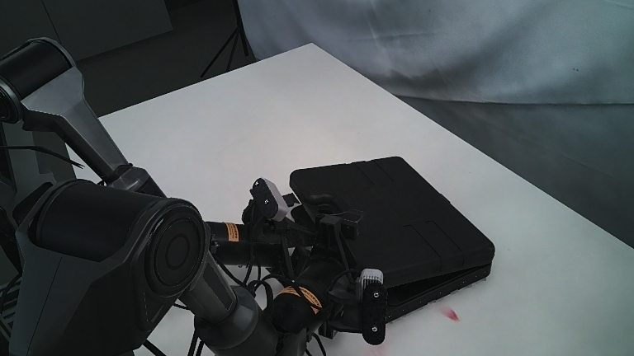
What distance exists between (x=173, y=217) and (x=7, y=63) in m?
0.396

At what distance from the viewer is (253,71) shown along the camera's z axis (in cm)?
143.8

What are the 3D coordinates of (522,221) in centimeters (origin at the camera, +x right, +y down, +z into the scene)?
(32.7, 6.9, 87.2)

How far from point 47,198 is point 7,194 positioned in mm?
506

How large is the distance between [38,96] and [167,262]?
0.372 m

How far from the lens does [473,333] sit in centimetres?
72.3

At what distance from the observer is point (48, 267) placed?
312 mm

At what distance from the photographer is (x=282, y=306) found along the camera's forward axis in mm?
571

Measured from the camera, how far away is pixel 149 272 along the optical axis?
30.6cm

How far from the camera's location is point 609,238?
81.9cm

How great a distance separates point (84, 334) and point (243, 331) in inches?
6.91

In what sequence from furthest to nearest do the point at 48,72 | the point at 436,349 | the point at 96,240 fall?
the point at 436,349
the point at 48,72
the point at 96,240

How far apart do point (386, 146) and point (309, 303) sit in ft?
1.838

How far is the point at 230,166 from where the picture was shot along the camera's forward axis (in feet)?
3.634

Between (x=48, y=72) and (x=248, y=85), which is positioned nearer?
(x=48, y=72)

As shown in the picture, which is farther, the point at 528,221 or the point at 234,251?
the point at 528,221

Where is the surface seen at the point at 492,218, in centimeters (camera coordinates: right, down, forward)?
(28.3, 6.6, 88.6)

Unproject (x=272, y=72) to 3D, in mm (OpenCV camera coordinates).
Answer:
(-114, -271, 1414)

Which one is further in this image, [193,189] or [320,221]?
[193,189]

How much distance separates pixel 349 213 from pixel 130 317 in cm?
42.0

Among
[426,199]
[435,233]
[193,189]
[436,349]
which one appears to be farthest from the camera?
[193,189]

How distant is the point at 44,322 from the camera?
302mm

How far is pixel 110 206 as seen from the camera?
1.064 feet
